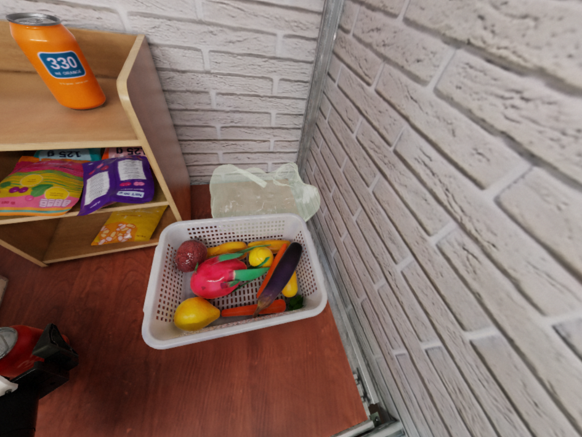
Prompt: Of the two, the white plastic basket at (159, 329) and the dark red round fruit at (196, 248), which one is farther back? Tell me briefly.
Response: The dark red round fruit, it's more distant.

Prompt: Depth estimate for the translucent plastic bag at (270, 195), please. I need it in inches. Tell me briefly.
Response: Roughly 23 in from the viewpoint.

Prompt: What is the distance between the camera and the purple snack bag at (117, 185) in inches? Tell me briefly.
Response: About 17 in from the camera.

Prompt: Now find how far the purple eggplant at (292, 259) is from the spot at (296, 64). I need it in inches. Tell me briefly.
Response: Looks like 20 in.

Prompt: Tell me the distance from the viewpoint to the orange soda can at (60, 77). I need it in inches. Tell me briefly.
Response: It's about 12 in away.

